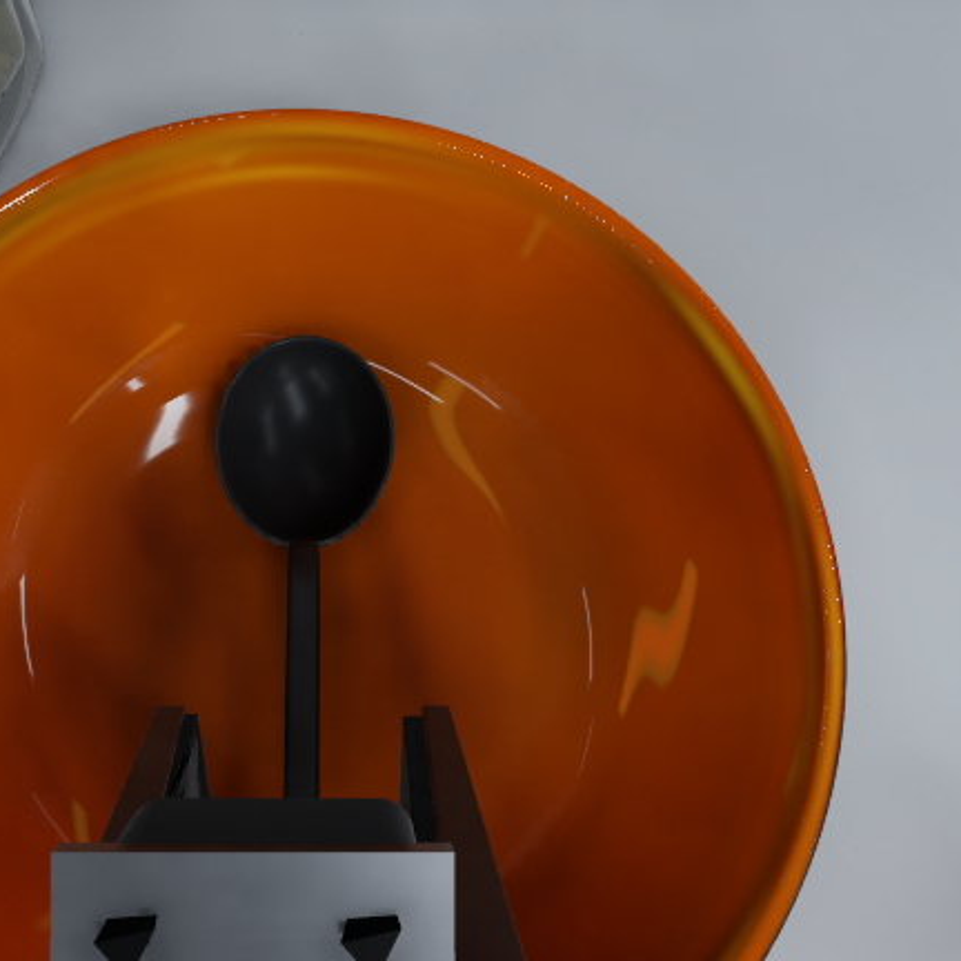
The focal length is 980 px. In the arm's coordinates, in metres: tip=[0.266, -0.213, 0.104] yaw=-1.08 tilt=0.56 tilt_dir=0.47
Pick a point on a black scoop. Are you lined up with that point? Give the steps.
Black scoop: pixel (274, 463)
Going straight down, the gripper lands at: (309, 754)
Offset right in the picture ≈ -0.009 m
Offset up in the picture ≈ 0.063 m
Picture right, in the arm's axes = (cos(yaw), sin(yaw)) = (cos(-1.08), sin(-1.08)) = (0.471, -0.882)
Picture up, in the arm's axes = (-sin(yaw), cos(yaw)) = (0.882, 0.471)
Move = offset right · picture right + offset up · picture up = -0.009 · (0.471, -0.882) + 0.063 · (0.882, 0.471) = (0.051, 0.038) m
New position = tip + move = (0.266, -0.213) + (0.051, 0.038) = (0.317, -0.175) m
Length of the move = √(0.051² + 0.038²) = 0.064 m
Lined up (within 0.02 m)? 0.064 ≥ 0.02, so no
